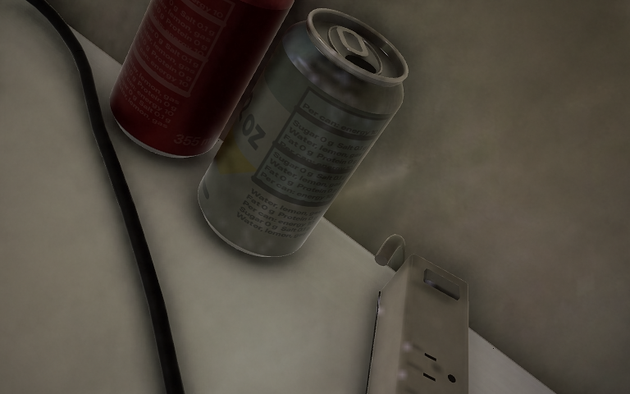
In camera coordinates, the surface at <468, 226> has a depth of 43.9 centimetres.
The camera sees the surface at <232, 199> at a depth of 38.0 centimetres.
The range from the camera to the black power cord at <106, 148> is 39.6 centimetres.
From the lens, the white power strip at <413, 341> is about 36.0 centimetres away.
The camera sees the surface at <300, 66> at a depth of 33.9 centimetres.
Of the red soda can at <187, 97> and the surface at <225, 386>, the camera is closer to the surface at <225, 386>.
